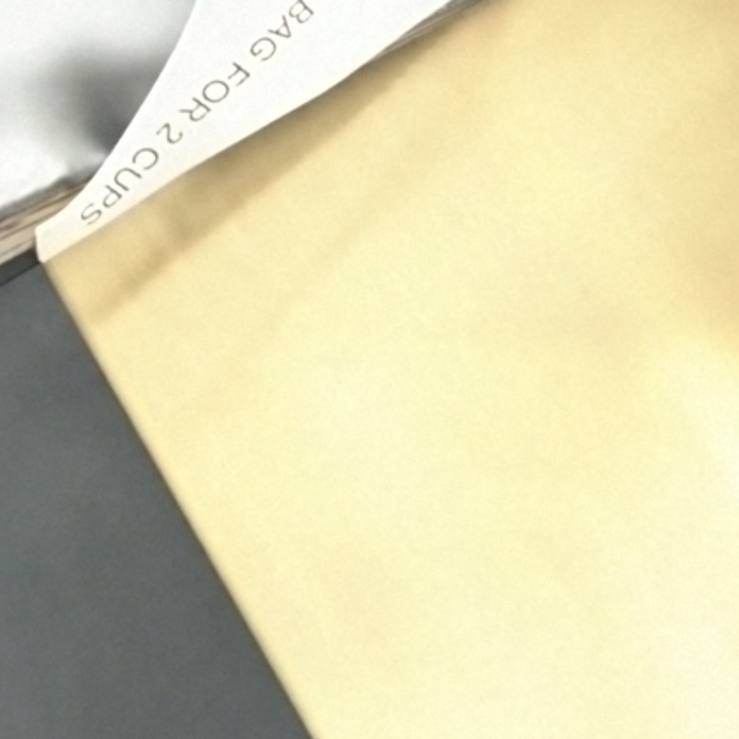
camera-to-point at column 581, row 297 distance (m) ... 1.6
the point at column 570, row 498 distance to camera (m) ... 1.6
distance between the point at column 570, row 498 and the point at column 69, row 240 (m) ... 0.2
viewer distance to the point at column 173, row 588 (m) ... 2.7
